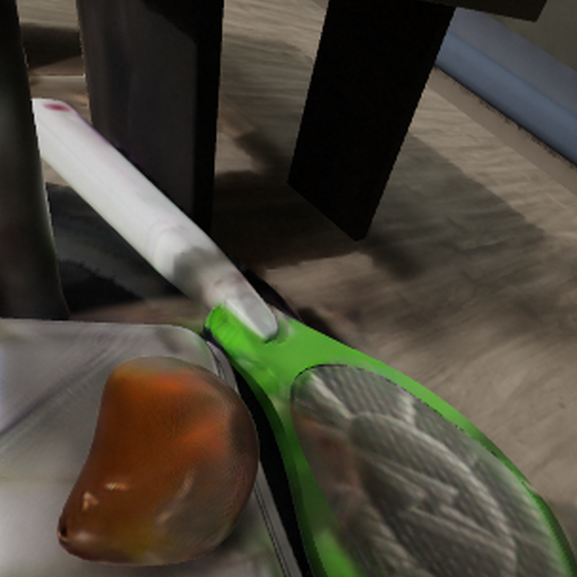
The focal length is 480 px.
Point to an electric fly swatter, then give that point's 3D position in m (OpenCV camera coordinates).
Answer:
(458, 532), at (0.098, 0.140, 0.239)

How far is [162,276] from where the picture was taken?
332 millimetres

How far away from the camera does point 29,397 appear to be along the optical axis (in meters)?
0.180

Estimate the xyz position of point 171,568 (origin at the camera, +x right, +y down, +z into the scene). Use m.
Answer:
(-0.038, 0.092, 0.143)

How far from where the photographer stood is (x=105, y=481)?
0.139 m

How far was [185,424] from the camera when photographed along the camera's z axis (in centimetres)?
15.8

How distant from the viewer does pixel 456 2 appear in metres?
0.317

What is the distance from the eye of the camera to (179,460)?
0.482 ft

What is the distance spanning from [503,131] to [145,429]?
108.8 cm

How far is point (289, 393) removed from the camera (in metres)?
0.271

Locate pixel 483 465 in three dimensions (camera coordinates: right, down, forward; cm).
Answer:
(13.4, 12.1, 29.3)

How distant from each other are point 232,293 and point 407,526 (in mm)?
171

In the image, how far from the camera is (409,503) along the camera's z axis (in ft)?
0.797
